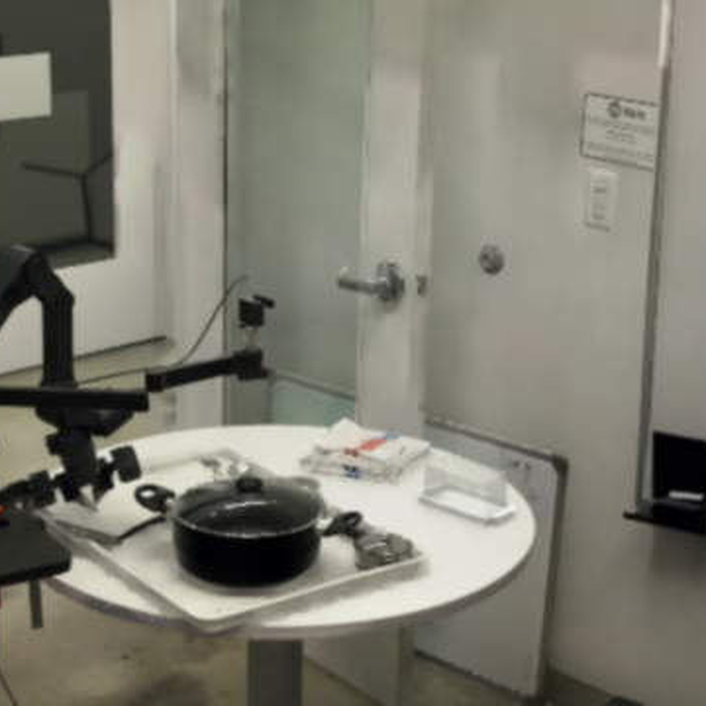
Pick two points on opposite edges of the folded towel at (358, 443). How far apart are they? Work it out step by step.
Physical size ≈ 16.6 cm
Edge pixels: (318, 437), (403, 451)
Apparent size = sqrt((403 - 318)^2 + (451 - 437)^2) = 86 px
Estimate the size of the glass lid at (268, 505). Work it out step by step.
Physical size ≈ 24.5 cm
Edge pixels: (173, 505), (325, 505)
Apparent size = 325 - 173 = 152 px
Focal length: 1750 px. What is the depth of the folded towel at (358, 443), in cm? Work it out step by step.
Distance from the camera = focal length * physical size / apparent size = 1750 * 16.6 / 86 = 337.8 cm
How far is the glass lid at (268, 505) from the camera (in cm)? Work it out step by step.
Distance from the camera = focal length * physical size / apparent size = 1750 * 24.5 / 152 = 282.1 cm
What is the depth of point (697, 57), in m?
3.334
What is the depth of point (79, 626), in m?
4.241
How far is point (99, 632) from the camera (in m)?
4.212
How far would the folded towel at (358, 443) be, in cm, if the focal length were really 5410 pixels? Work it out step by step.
Distance from the camera = focal length * physical size / apparent size = 5410 * 16.6 / 86 = 1044.3 cm
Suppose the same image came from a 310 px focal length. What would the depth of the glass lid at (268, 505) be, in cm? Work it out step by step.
Distance from the camera = focal length * physical size / apparent size = 310 * 24.5 / 152 = 50.0 cm
